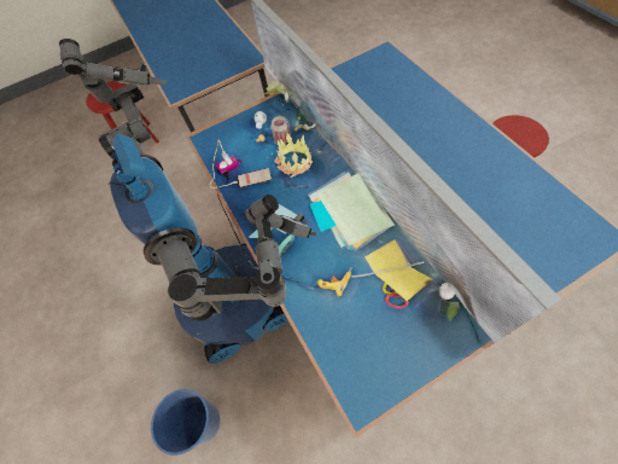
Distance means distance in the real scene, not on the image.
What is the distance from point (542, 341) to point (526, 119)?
1.250 meters

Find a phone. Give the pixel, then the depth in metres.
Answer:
(266, 173), 1.733 metres

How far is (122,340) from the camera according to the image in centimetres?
219.9

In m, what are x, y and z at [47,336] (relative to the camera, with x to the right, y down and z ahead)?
(-1.612, 0.644, 2.259)

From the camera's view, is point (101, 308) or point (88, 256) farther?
point (88, 256)

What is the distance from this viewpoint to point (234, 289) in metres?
0.992

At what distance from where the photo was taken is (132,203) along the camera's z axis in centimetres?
115.4

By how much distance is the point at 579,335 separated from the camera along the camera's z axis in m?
1.953

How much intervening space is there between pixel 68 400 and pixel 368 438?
65.78 inches

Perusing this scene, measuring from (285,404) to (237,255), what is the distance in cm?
83.8

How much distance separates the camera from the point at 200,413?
6.406ft

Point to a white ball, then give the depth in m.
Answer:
(447, 291), 1.326 m

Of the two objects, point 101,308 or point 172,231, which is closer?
point 172,231

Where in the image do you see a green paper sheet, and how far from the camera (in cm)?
(360,216), 156.0 cm

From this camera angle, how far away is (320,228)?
5.137 feet

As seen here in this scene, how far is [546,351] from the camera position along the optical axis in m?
1.933

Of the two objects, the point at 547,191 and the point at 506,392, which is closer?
the point at 547,191

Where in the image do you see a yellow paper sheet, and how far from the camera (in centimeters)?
(410,283), 139.6 centimeters

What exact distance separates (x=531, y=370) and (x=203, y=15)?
114.68 inches

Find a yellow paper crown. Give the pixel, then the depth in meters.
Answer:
(284, 149), 1.754 meters

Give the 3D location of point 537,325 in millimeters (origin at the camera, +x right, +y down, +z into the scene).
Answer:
(1248, 510, 1998)

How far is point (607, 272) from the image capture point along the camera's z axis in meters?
2.099
